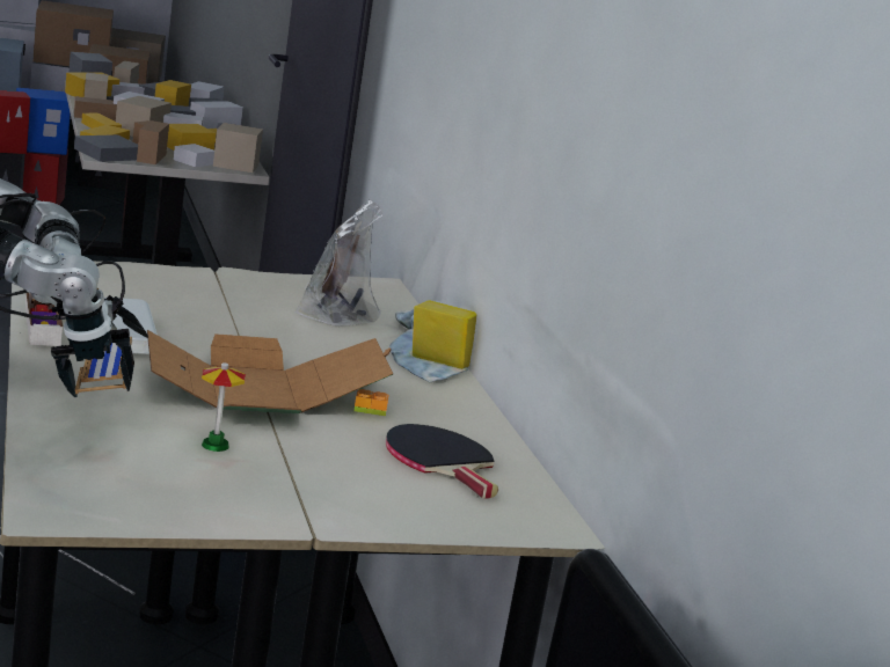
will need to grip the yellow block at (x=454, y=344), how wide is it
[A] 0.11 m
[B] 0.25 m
[A] 0.11 m
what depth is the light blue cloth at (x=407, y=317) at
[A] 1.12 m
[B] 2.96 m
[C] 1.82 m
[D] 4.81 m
[B] 2.96 m
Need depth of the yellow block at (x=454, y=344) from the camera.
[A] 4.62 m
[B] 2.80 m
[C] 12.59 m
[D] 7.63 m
[B] 2.80 m
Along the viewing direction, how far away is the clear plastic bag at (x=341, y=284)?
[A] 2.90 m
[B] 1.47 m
[A] 2.90 m
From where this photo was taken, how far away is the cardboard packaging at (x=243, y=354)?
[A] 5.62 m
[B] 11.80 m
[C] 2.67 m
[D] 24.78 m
[C] 2.67 m
